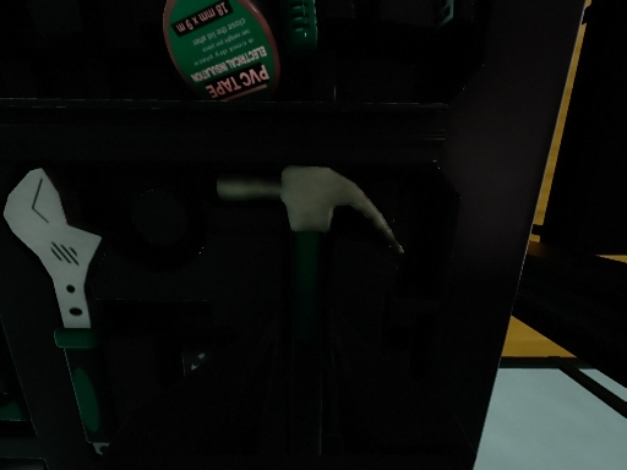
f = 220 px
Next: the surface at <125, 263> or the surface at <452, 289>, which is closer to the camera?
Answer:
The surface at <125, 263>.
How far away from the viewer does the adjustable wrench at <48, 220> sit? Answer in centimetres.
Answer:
Approximately 12.3 centimetres.
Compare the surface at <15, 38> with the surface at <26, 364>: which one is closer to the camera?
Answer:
The surface at <15, 38>.
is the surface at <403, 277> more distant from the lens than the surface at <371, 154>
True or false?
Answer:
True.
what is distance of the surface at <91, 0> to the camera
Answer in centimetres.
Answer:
Approximately 10.9 centimetres.
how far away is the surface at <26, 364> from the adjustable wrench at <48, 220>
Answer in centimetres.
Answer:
Approximately 10.2 centimetres.
